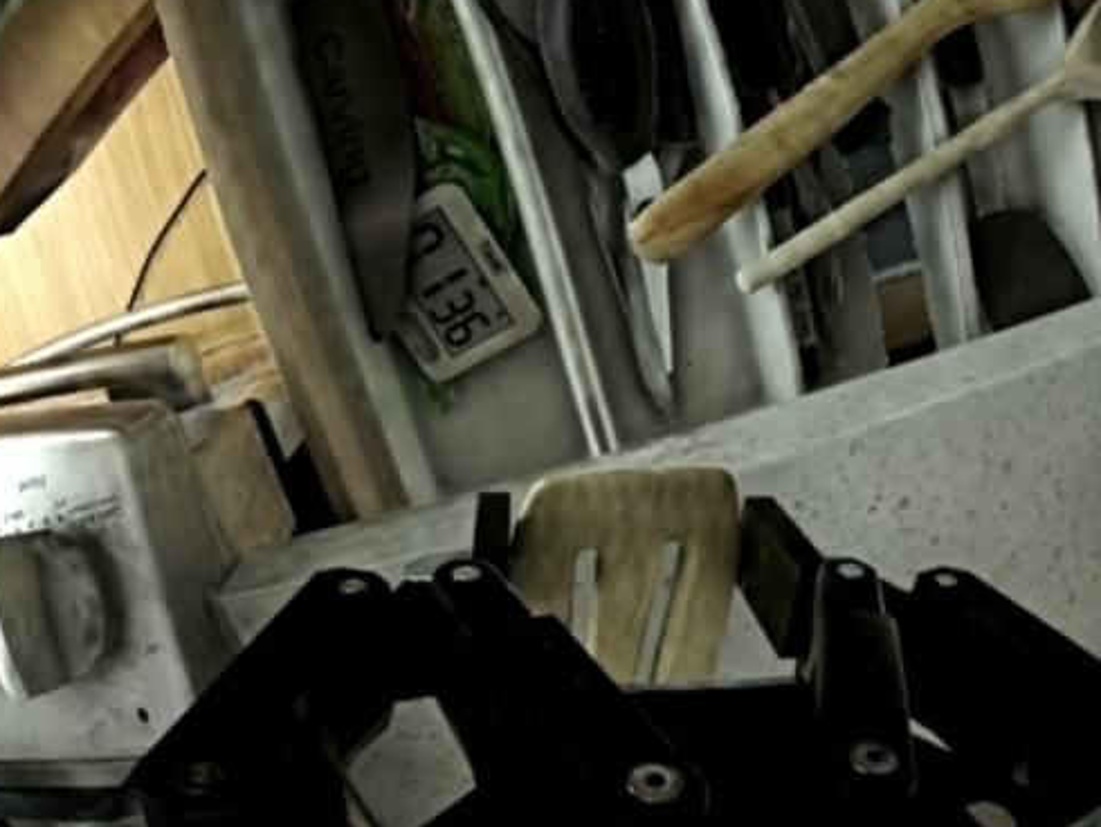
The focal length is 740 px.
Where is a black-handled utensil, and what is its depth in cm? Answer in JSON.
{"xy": [823, 16], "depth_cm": 26.8}
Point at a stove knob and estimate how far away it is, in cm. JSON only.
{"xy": [61, 639], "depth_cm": 19.8}
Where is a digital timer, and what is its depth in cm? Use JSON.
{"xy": [452, 252], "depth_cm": 32.5}
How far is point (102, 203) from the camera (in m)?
1.069
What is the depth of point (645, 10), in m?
0.277
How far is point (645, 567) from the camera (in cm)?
15.8
